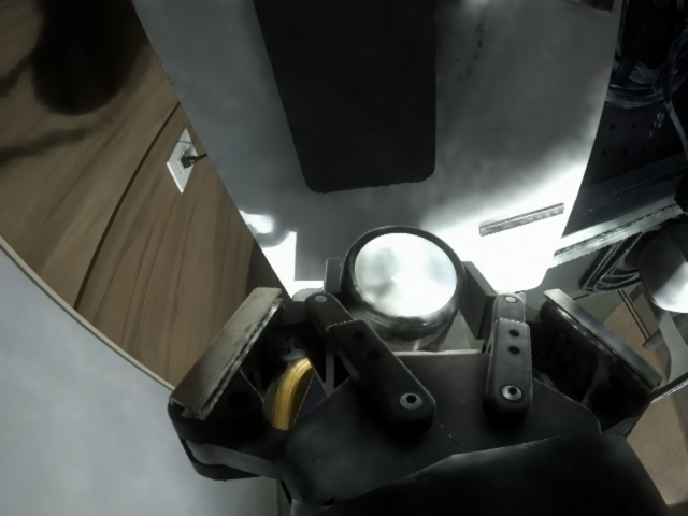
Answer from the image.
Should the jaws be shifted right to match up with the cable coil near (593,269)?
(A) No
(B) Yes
B
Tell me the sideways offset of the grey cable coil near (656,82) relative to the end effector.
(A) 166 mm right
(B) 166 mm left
A
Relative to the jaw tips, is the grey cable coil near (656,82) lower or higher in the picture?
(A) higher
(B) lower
A
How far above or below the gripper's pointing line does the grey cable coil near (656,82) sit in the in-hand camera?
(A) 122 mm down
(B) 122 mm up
B
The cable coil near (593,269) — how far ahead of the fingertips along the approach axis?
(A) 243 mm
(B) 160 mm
B
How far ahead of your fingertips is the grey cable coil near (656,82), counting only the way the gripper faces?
11 mm
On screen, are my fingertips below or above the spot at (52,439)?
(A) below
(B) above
B
